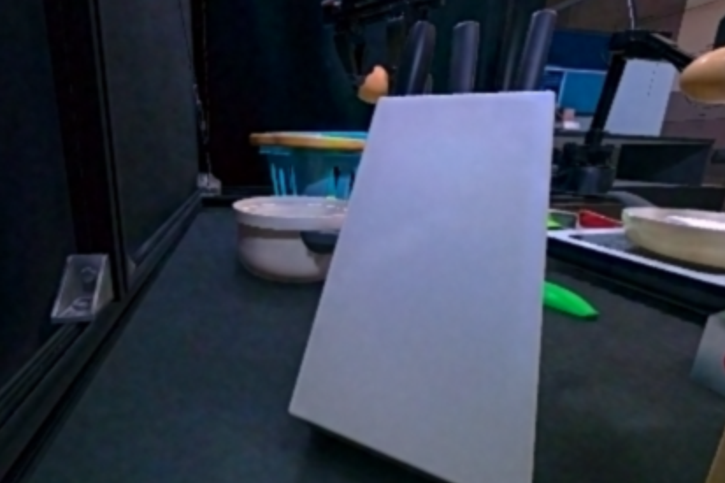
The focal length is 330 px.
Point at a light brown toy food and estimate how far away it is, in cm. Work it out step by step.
Location: (717, 71)
Edges: (711, 52), (720, 103)
Apparent span = sqrt((720 - 711)^2 + (103 - 52)^2) = 52 px
Real span ≈ 3.9 cm
Depth = focal length * real span / apparent span = 330 * 3.9 / 52 = 24.8 cm
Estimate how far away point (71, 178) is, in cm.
18.0
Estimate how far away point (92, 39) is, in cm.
16.9
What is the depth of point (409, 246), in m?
0.12
